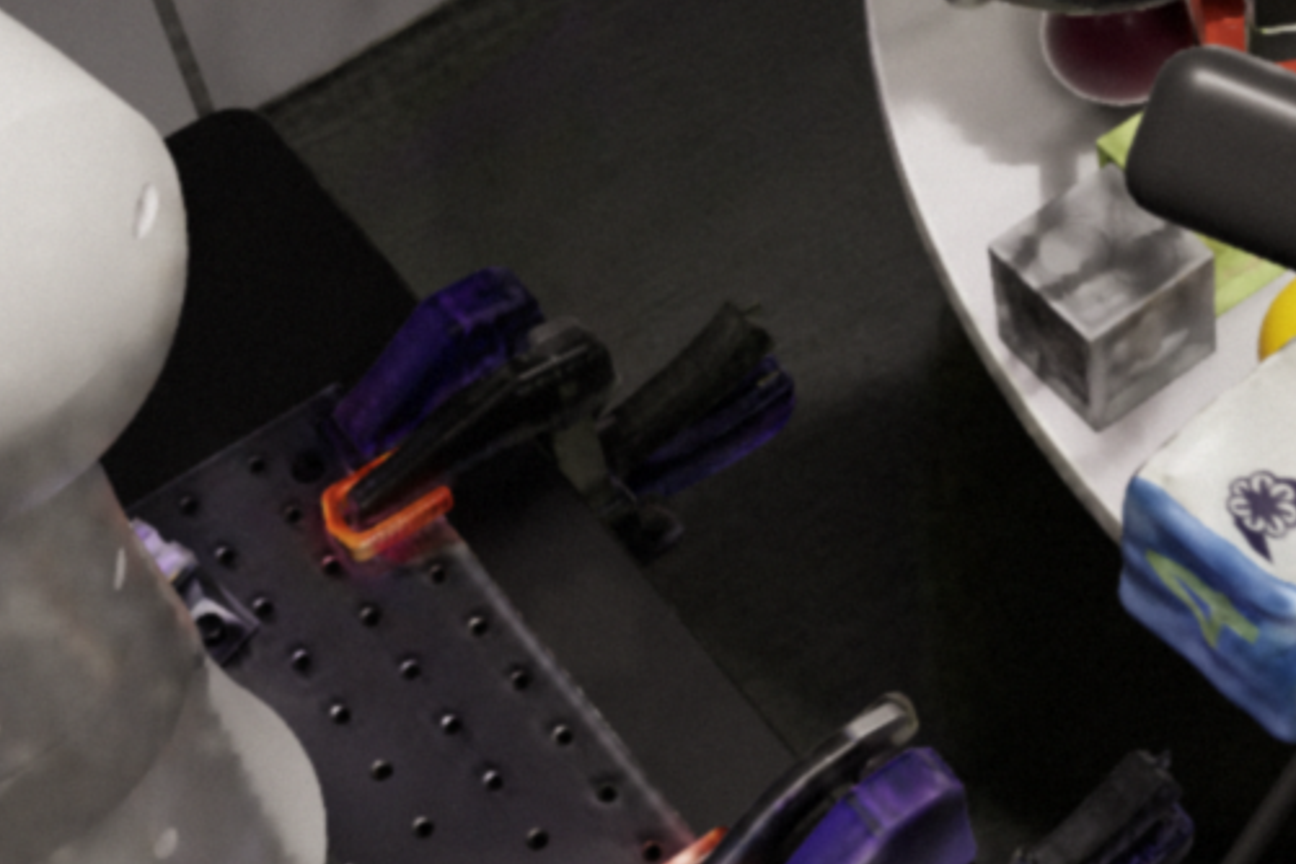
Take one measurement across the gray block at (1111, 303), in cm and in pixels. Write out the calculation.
Actual size ≈ 7.6 cm
Opposite edges: (1043, 207), (1169, 384)
Size in the image = √((1169 − 1043)² + (384 − 207)²) = 217 px
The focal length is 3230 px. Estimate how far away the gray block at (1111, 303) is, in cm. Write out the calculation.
Distance from the camera = focal length × actual size / size in the image = 3230 × 7.6 / 217 = 113.1 cm
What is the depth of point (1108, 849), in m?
1.03
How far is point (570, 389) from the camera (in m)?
1.05
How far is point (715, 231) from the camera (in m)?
2.10
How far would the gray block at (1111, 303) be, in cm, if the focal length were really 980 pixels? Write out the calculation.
Distance from the camera = focal length × actual size / size in the image = 980 × 7.6 / 217 = 34.3 cm
